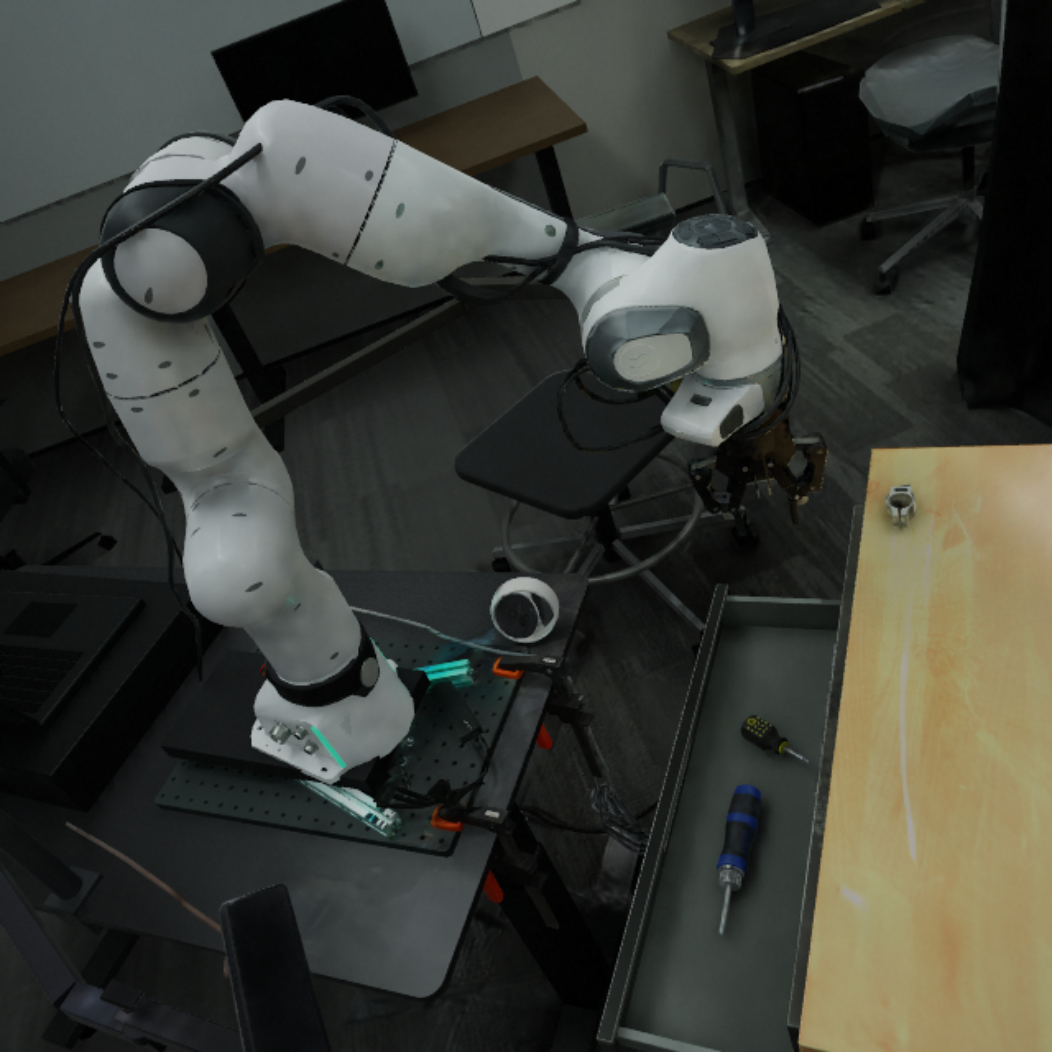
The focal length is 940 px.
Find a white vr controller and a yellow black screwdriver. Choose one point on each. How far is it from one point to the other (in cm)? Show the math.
White vr controller: at (507, 607), depth ~ 128.3 cm
Yellow black screwdriver: at (771, 740), depth ~ 119.1 cm
Gap in the image plane ~ 37.4 cm
Depth gap = 128.3 - 119.1 = 9.2 cm
Distance = sqrt(gap in the image plane**2 + depth gap**2) = sqrt(37.4**2 + 9.2**2) = 38.5 cm
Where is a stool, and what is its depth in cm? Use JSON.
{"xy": [539, 447], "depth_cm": 207.2}
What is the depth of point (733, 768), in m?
1.21
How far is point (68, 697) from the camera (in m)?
1.34
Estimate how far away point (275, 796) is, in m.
1.20
